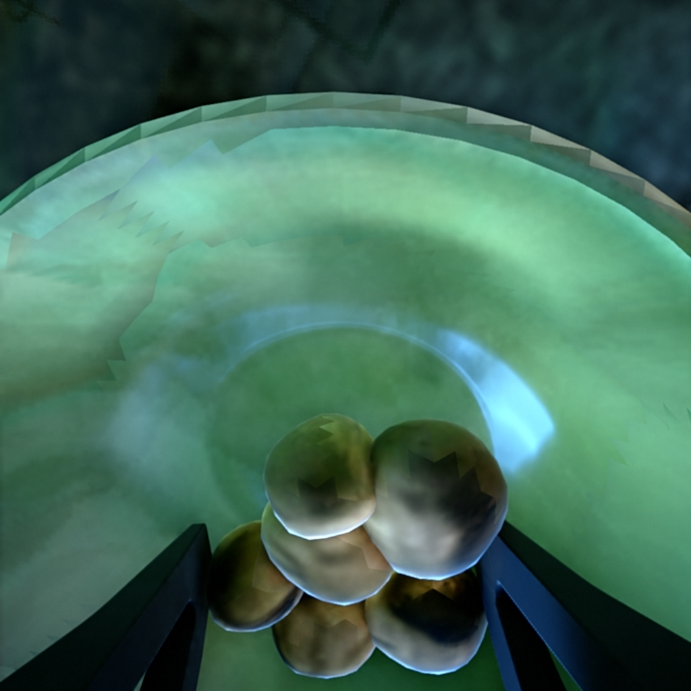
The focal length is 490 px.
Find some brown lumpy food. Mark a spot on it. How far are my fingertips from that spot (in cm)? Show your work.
Where the fingertips would meet: pixel (343, 537), depth ≈ 10.8 cm
Brown lumpy food: pixel (373, 579), depth ≈ 8.9 cm
Forward = object depth − fingertip depth = 8.9 − 10.8 = -1.9 cm
Right of the fingertips ≈ 0.6 cm
Down from the fingertips ≈ 0.0 cm
Straight-line distance = √(forward² + right² + down²) = √((-1.9)² + 0.6² + 0.0²) = 2.0 cm
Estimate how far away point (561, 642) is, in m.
0.07
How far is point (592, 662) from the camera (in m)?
0.06
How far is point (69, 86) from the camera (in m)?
0.11
